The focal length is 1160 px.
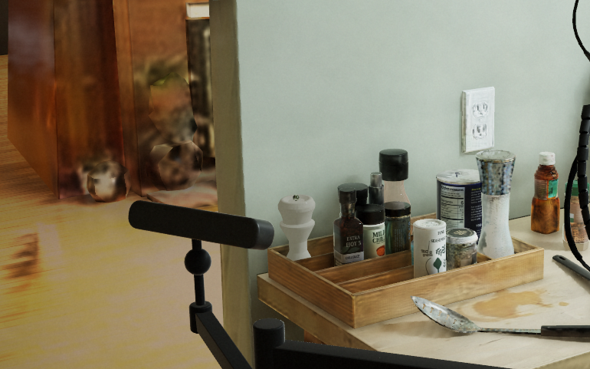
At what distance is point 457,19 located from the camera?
2.02 metres

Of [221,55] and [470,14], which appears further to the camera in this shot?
[470,14]

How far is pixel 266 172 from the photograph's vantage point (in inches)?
75.02

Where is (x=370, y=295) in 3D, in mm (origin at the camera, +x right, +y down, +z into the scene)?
(110, 162, 1692)

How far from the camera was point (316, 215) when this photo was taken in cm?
196.8

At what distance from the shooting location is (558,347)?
160.1 cm

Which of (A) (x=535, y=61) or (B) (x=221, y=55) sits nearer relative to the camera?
(B) (x=221, y=55)

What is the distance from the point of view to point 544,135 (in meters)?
2.17

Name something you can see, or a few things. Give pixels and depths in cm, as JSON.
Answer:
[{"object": "white grinder", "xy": [299, 217], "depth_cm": 184.5}, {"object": "wooden organiser tray", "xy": [355, 294], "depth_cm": 168.1}, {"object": "dark bottle", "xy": [350, 243], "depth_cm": 183.2}]

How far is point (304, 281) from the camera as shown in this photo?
1.80 m

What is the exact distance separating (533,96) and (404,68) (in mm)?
297

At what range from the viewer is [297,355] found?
995 mm

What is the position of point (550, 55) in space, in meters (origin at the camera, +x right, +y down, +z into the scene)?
(0.474, -0.239, 2.139)

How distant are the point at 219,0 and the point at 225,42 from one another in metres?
0.07

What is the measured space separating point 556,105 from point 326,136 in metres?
0.50

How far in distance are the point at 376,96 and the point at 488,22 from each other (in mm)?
259

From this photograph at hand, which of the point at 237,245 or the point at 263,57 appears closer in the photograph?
the point at 237,245

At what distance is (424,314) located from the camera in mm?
1662
